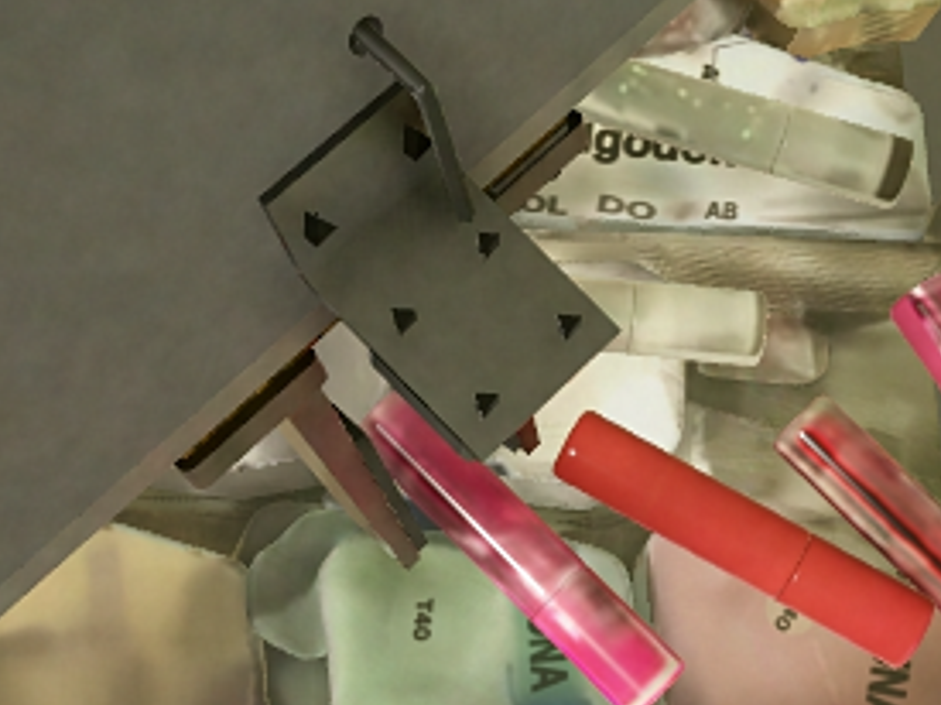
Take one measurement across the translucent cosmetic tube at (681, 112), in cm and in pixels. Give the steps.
Real size ≈ 1.7 cm
Edges: (672, 146), (693, 75)
Apparent size = √((693 - 672)² + (146 - 75)²) = 74 px
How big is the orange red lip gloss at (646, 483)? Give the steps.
Real size ≈ 5.6 cm
Edges: (564, 438), (796, 567)
Apparent size = √((796 - 564)² + (567 - 438)²) = 265 px
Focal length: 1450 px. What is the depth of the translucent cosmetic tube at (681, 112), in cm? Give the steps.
Depth = focal length × real size / apparent size = 1450 × 1.7 / 74 = 33.3 cm
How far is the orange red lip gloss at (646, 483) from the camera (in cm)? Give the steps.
Depth = focal length × real size / apparent size = 1450 × 5.6 / 265 = 30.6 cm
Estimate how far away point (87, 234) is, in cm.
16.8
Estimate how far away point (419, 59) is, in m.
0.191
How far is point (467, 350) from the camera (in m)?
0.198
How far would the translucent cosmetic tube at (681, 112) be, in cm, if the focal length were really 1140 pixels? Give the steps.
Depth = focal length × real size / apparent size = 1140 × 1.7 / 74 = 26.2 cm
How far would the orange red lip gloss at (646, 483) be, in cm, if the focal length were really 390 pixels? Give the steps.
Depth = focal length × real size / apparent size = 390 × 5.6 / 265 = 8.2 cm
